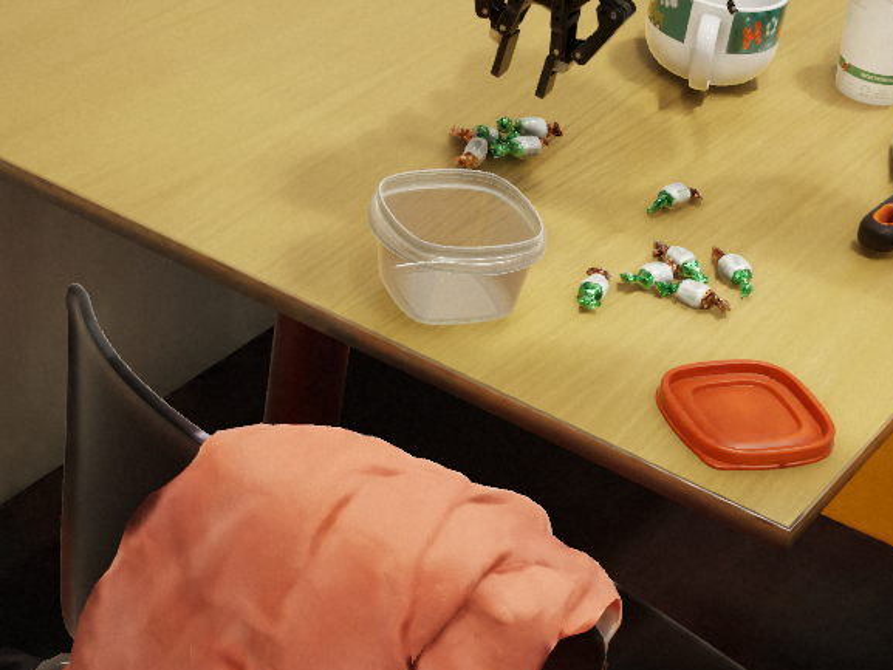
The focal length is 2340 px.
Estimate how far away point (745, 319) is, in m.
1.737
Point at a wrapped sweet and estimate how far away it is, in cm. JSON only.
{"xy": [477, 150], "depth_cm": 185.7}
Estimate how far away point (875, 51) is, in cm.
205.8
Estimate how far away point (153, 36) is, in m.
1.971
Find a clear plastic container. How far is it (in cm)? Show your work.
Pixel: (482, 257)
Edges: (377, 253), (546, 237)
Size in pixels = sqrt((546 - 377)^2 + (253 - 237)^2) = 170 px
Physical size: about 12.1 cm
Distance = focal length * physical size / size in pixels = 2340 * 12.1 / 170 = 166.6 cm
